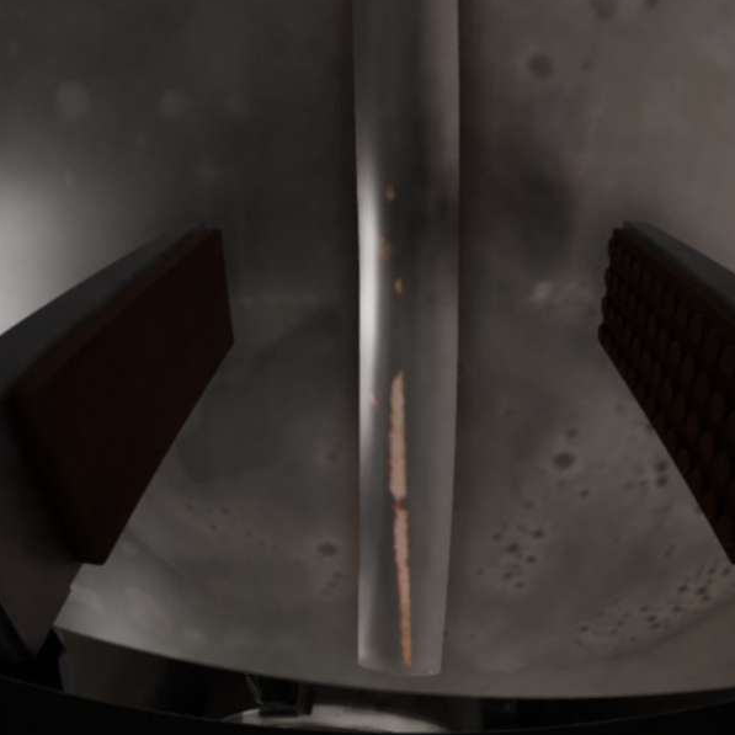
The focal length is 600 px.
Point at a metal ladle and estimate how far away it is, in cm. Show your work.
Pixel: (421, 349)
Opposite edges: (359, 281), (457, 279)
Size in pixels = √((457 − 359)² + (281 − 279)²) = 98 px
True size ≈ 1.6 cm
Distance from the camera = focal length × true size ÷ size in pixels = 600 × 1.6 ÷ 98 = 9.8 cm
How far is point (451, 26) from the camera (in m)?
0.080
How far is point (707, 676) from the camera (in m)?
0.175
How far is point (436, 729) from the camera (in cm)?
36.8
